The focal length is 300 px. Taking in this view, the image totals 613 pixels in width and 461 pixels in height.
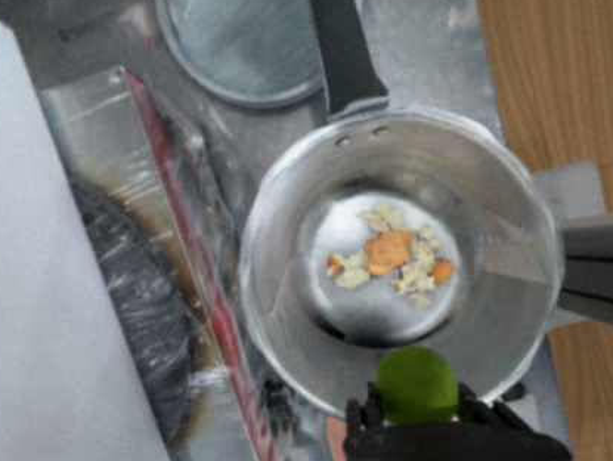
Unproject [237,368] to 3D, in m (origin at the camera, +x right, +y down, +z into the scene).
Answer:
(-0.068, 0.146, 0.305)

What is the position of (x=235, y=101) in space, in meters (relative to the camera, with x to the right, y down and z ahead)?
(-0.077, -0.149, 0.412)

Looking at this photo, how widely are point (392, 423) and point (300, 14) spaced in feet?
1.529

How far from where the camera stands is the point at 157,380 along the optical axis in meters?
0.288

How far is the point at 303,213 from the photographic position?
1.249 feet

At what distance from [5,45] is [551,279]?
18.64 inches

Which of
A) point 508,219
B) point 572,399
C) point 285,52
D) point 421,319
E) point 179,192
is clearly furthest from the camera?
point 572,399

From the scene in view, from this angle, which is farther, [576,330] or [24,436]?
[576,330]

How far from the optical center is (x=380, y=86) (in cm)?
23.0

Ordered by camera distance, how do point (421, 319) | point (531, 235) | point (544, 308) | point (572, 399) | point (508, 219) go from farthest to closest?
point (572, 399) → point (421, 319) → point (508, 219) → point (531, 235) → point (544, 308)

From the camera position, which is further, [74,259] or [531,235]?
[74,259]

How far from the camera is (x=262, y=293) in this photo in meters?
0.266

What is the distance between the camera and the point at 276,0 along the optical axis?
0.432 m

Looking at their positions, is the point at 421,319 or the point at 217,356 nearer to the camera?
the point at 217,356

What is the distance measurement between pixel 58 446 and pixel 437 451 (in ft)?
0.823

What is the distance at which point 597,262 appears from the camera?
446 millimetres

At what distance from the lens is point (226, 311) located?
1.080 feet

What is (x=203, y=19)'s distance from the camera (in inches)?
17.67

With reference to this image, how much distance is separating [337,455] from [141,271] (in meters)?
0.346

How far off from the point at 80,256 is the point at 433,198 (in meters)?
0.368

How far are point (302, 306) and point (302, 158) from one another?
0.667 feet

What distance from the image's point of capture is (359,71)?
0.767 ft

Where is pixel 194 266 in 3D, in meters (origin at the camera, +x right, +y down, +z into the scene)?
(-0.102, 0.040, 0.305)
